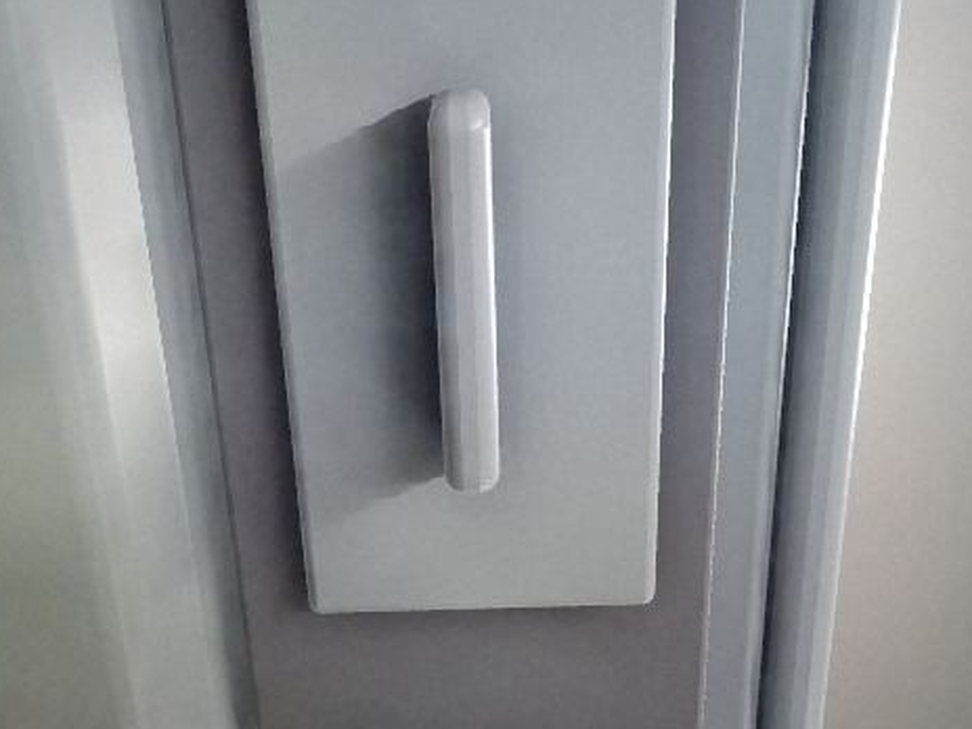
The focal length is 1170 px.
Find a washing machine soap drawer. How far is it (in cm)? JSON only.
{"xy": [474, 181], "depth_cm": 13.0}
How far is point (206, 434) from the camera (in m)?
0.162
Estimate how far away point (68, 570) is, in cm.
15.0
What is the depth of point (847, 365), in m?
0.157
